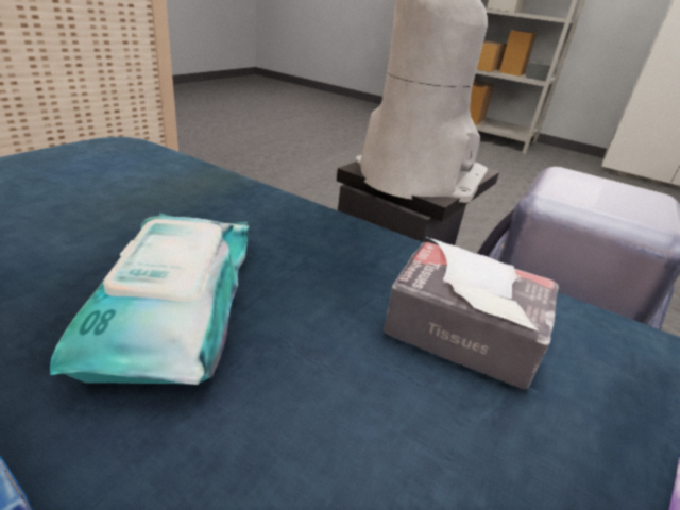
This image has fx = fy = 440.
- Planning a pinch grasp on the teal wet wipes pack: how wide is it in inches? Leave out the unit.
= 3.6
